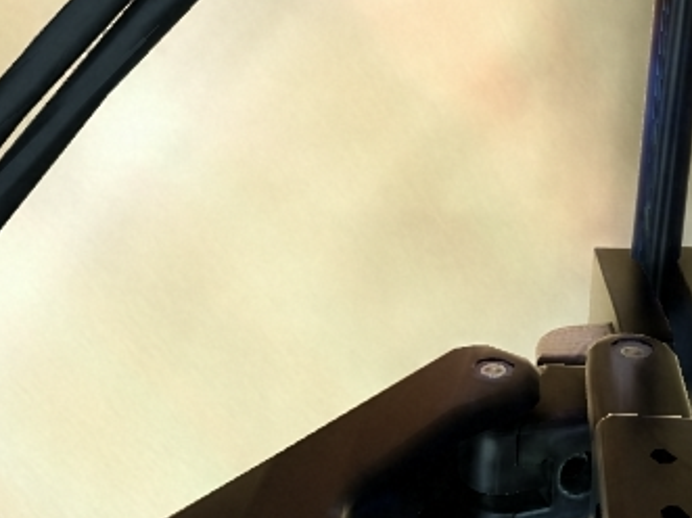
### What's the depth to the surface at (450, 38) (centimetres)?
17.3 centimeters.

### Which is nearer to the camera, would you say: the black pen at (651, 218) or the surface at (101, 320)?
The black pen at (651, 218).

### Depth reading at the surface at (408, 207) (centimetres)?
18.7 centimeters.

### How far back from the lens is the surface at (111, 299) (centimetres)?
20.3 centimeters.

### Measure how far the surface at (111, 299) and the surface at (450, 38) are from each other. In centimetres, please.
8.8 centimeters.

